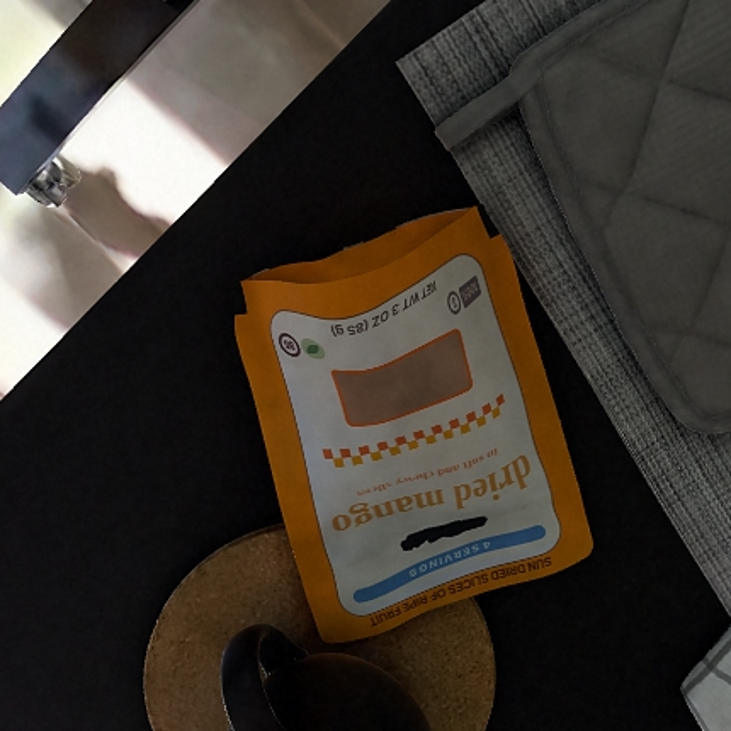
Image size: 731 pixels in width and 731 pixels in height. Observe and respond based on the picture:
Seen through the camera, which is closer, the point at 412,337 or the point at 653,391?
the point at 412,337

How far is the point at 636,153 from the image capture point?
0.422 metres

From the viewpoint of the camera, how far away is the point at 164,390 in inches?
17.88

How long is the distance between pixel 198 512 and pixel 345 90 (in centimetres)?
21.5

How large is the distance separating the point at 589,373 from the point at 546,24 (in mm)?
162

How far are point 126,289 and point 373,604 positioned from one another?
0.633 ft

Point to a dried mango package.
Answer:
(454, 376)

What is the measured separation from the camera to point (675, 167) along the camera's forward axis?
0.422 meters

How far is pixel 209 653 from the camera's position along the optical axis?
47.9 centimetres

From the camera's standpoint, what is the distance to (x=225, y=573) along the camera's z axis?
468mm

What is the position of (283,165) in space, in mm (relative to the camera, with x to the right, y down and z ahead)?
(-37, -90, 430)

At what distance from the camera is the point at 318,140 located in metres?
0.428

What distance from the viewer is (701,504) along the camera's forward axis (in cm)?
47.7

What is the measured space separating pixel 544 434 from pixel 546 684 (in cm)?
14.5

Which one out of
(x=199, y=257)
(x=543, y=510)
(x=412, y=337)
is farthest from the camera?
(x=543, y=510)

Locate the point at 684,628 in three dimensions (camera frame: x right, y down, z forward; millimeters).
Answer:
(170, 140, 496)

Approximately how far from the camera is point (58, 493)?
1.527 feet
